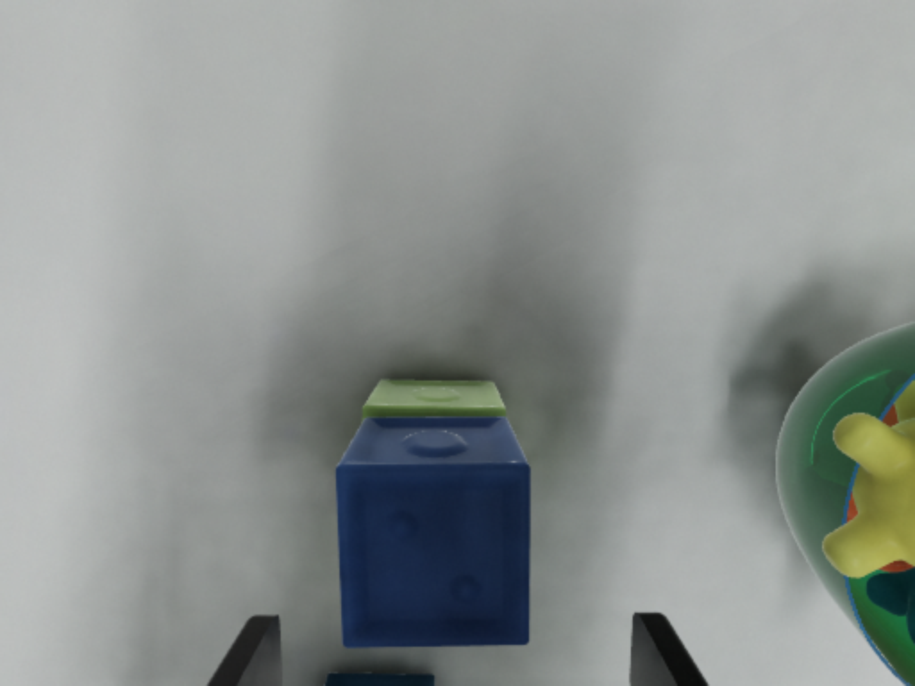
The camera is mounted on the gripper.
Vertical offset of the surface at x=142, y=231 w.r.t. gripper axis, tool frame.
Up: 0.104m

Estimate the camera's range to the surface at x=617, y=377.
0.251m

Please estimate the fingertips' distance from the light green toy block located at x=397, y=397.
0.102m

